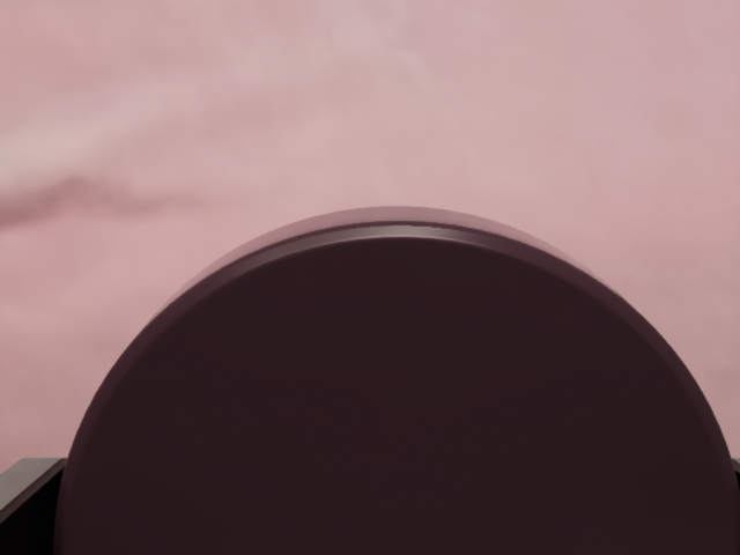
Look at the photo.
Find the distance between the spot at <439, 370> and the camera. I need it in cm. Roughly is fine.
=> roughly 8 cm
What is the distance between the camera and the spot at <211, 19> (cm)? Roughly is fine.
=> roughly 22 cm
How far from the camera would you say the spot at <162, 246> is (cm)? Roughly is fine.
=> roughly 23 cm
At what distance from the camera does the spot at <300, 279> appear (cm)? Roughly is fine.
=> roughly 8 cm
